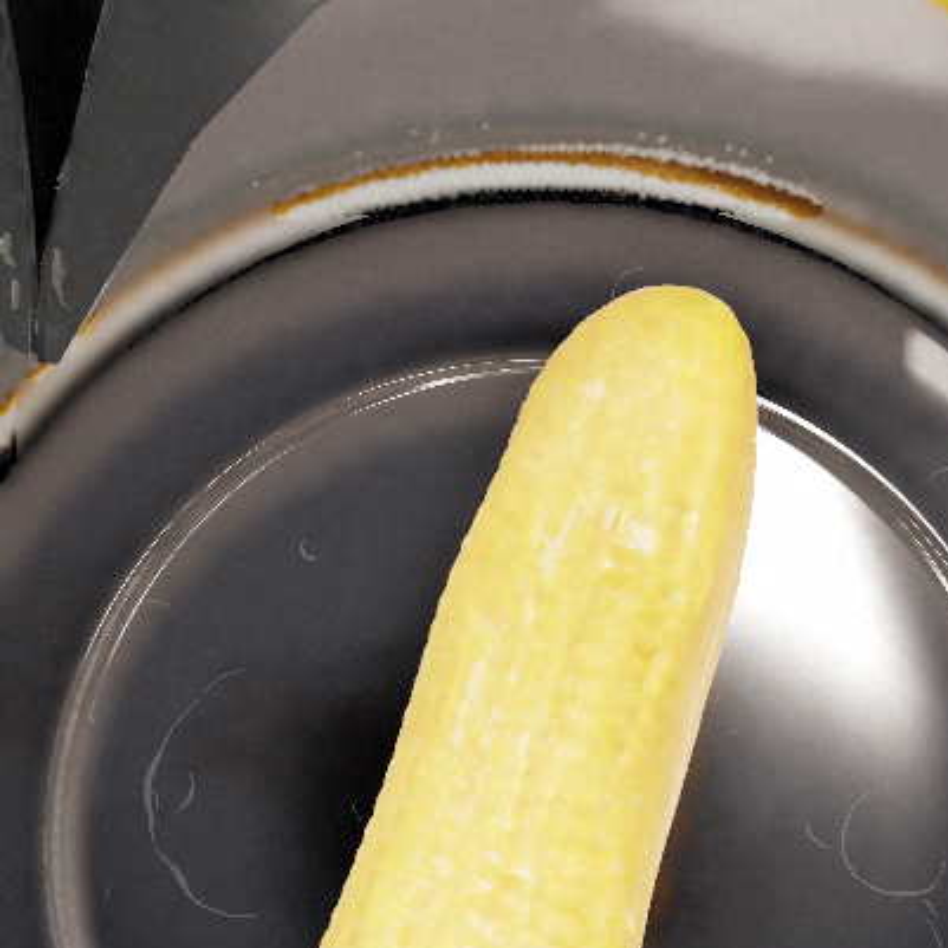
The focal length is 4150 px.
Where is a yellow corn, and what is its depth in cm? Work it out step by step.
Pixel: (592, 521)
Edge pixels: (402, 722), (680, 789)
Size in pixels = √((680 - 402)² + (789 - 722)²) = 286 px
Actual size ≈ 3.6 cm
Depth = focal length × actual size / size in pixels = 4150 × 3.6 / 286 = 52.2 cm
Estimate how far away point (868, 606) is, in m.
0.557
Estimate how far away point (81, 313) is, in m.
0.362
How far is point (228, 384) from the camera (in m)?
0.567
